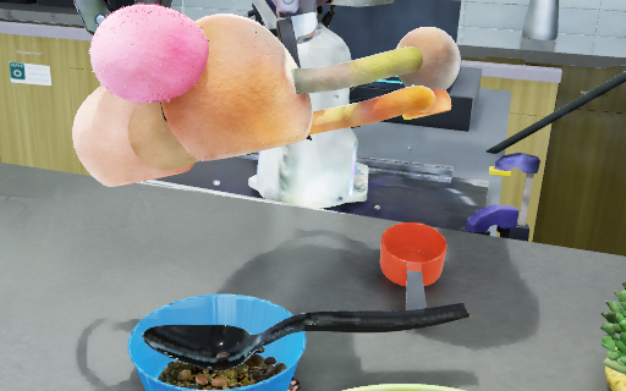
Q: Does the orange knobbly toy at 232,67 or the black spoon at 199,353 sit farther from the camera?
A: black spoon
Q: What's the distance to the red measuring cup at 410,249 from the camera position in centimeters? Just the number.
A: 67.4
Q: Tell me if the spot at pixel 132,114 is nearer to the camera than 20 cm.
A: Nope.
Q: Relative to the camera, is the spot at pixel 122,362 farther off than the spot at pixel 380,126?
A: Nope.
